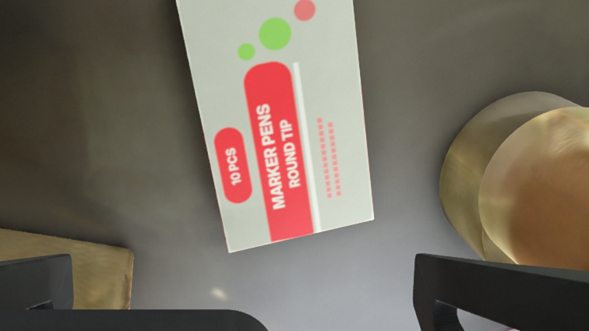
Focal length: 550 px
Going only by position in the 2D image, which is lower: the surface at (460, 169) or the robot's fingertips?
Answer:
The robot's fingertips
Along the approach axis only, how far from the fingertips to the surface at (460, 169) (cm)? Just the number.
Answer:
16.3
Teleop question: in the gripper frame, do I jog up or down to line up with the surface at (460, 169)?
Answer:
down
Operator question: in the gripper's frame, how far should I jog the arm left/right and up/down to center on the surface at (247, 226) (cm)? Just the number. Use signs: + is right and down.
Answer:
(0.2, 3.9)
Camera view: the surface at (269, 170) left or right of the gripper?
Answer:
right
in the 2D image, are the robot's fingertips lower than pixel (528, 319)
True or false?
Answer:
False
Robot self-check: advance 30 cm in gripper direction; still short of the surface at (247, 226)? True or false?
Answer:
False
